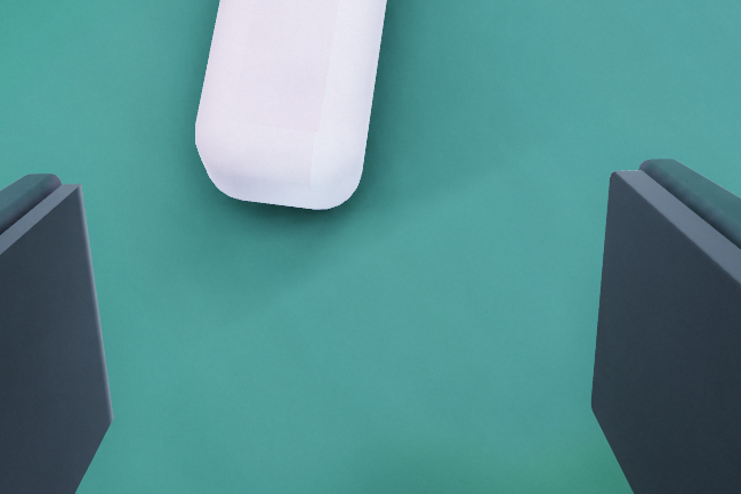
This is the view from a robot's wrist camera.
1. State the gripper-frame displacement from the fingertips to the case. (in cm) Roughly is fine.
0 left; 2 up; 7 forward
